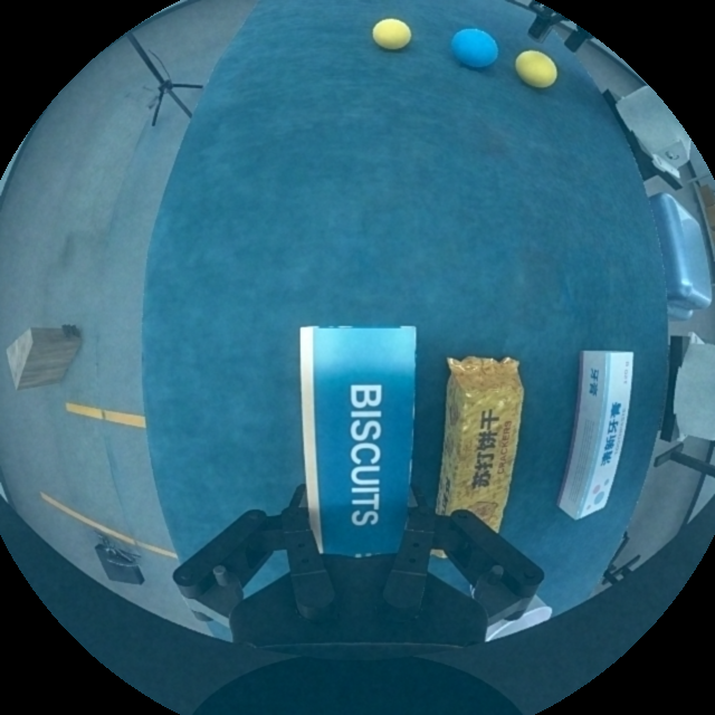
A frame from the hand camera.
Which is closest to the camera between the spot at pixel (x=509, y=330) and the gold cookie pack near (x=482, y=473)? the gold cookie pack near (x=482, y=473)
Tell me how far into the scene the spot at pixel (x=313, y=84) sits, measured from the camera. about 199 millimetres
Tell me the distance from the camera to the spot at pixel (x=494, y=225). about 214 millimetres
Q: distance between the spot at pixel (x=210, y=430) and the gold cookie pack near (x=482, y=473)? about 236 millimetres
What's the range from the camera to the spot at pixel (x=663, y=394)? about 233 millimetres
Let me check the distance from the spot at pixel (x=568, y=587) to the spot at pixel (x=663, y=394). about 356 millimetres
